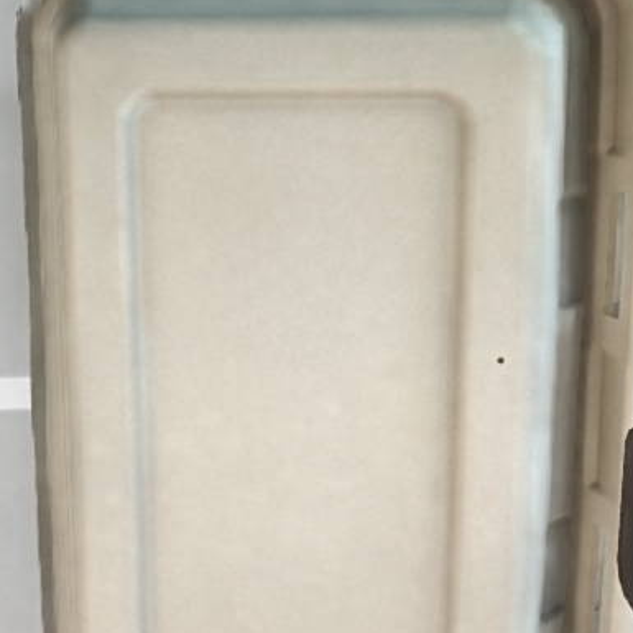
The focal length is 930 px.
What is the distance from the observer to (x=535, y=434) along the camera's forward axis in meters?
0.22

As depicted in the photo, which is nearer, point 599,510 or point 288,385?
point 288,385

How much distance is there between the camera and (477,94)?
194mm

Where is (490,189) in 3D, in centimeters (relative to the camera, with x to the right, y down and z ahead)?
(3.7, -2.7, 19.9)

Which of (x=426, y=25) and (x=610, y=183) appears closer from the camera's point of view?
(x=426, y=25)

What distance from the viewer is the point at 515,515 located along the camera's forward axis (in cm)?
21.9

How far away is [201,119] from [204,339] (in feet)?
0.17

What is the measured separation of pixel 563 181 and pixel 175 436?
11.0 centimetres

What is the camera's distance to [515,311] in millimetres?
205

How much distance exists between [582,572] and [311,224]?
0.12 meters

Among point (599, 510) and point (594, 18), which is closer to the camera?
point (594, 18)

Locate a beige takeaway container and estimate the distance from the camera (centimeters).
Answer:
(406, 171), 20.2 centimeters

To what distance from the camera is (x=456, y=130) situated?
199 millimetres

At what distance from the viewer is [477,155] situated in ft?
0.65

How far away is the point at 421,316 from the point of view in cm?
21.1

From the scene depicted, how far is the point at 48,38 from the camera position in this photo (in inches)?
8.74

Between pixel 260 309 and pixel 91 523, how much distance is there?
67 mm

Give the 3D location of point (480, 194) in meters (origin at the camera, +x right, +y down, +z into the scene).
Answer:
(0.035, -0.026, 0.199)
